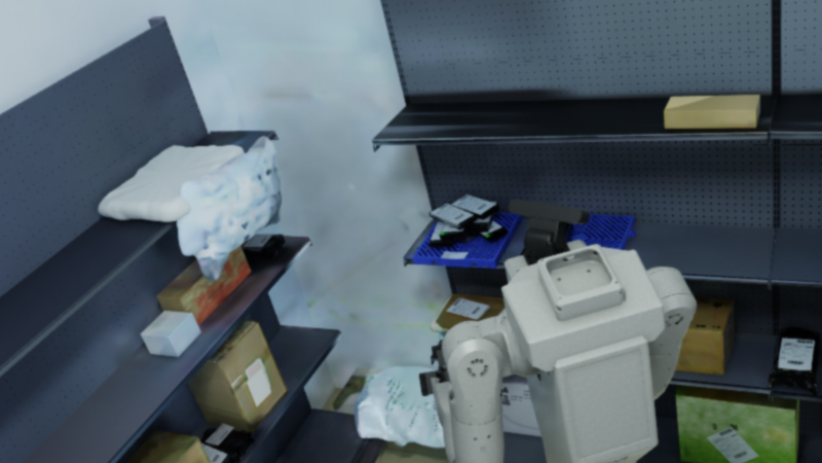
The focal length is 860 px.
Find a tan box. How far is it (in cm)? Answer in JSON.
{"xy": [737, 114], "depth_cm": 231.5}
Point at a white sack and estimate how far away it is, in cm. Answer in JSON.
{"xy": [184, 189], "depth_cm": 251.9}
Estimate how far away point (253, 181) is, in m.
2.721
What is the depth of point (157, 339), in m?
2.718
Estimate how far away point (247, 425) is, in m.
2.998
